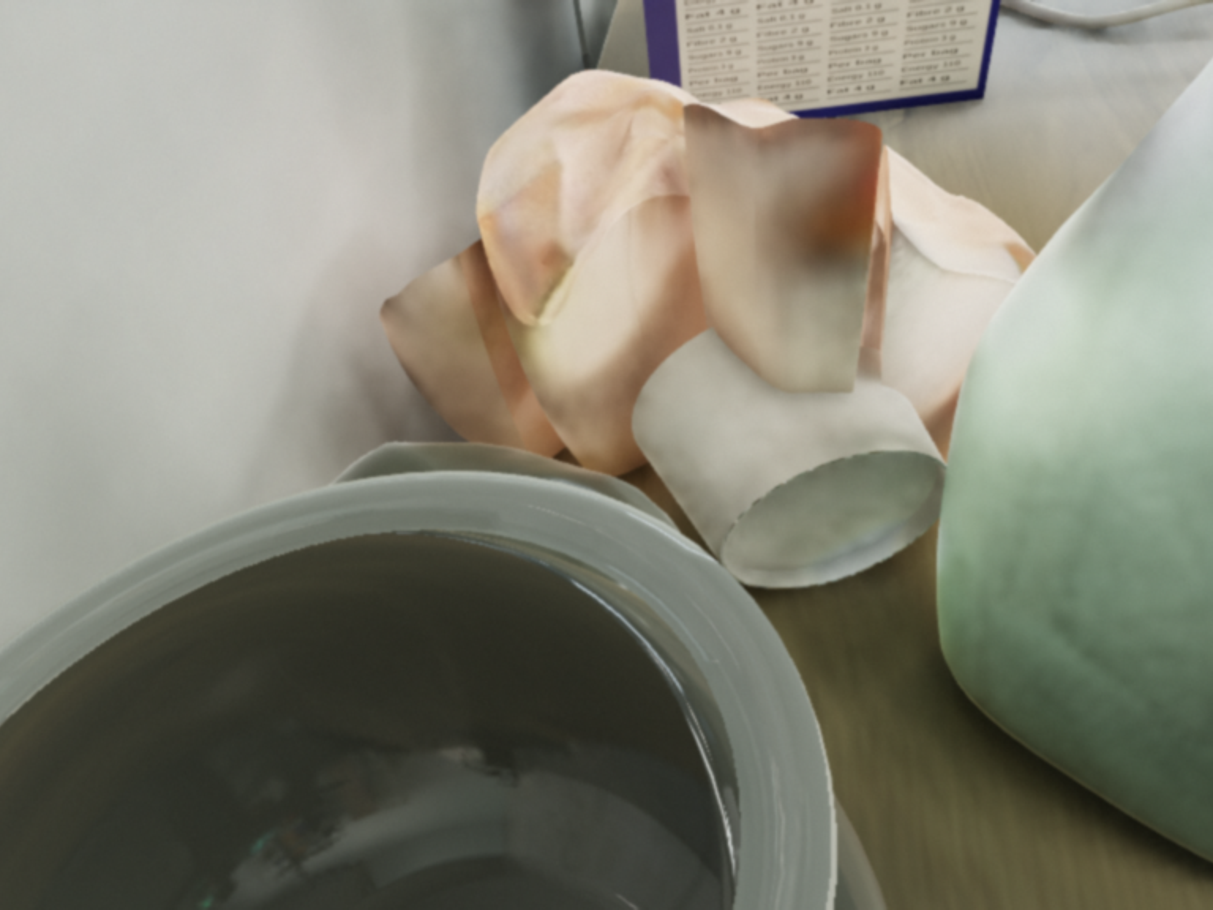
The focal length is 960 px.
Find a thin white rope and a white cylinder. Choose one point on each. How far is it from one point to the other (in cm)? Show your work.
Thin white rope: pixel (1095, 21), depth ≈ 48.0 cm
White cylinder: pixel (751, 458), depth ≈ 25.1 cm
Offset across the image ≈ 32.2 cm
Depth offset = 48.0 - 25.1 = 22.9 cm
Total distance = √(offset across the image² + depth offset²) = √(32.2² + 22.9²) = 39.5 cm
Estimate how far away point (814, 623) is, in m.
0.275
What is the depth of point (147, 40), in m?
0.238
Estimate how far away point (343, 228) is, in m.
0.338
